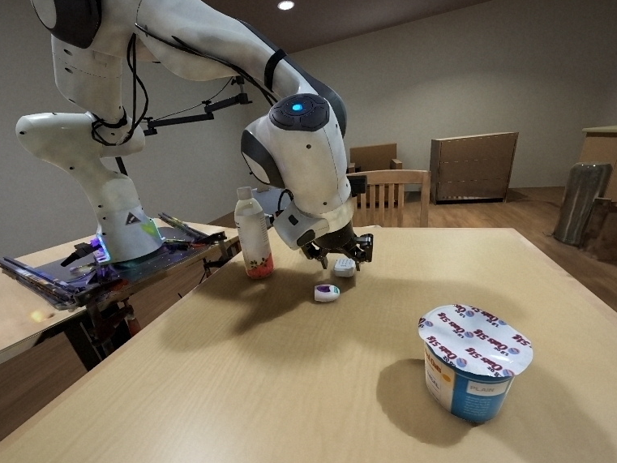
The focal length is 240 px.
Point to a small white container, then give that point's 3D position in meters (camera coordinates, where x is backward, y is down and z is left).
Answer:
(325, 290), at (-0.451, 0.111, -0.033)

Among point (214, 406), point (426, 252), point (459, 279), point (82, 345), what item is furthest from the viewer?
point (82, 345)

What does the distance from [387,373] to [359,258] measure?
213 millimetres

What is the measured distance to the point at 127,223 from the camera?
26.60 inches

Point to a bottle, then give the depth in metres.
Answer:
[250,226], 0.512 metres

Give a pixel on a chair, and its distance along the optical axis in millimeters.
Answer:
[412,175], 1119 millimeters

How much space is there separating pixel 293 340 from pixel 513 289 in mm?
396

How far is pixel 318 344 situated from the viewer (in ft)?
1.186

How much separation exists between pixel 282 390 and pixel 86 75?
0.695 m

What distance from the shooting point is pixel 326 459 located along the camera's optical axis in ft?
0.756

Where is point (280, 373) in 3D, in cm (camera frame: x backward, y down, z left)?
(-32.3, 19.1, 3.7)

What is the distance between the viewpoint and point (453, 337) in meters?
0.248

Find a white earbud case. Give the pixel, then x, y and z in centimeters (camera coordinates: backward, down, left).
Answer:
(340, 267), at (-52.2, 7.9, -6.9)

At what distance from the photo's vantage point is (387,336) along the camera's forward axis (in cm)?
35.9

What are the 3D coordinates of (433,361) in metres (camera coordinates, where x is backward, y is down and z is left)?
(-0.249, 0.135, -0.130)

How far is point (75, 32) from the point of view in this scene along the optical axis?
14.67 inches

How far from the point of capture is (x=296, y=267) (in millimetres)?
588

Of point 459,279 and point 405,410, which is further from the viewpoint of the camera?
point 459,279

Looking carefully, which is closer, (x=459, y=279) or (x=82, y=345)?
(x=459, y=279)

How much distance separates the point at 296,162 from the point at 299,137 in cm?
3.0

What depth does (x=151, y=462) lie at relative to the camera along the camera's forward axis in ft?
0.802
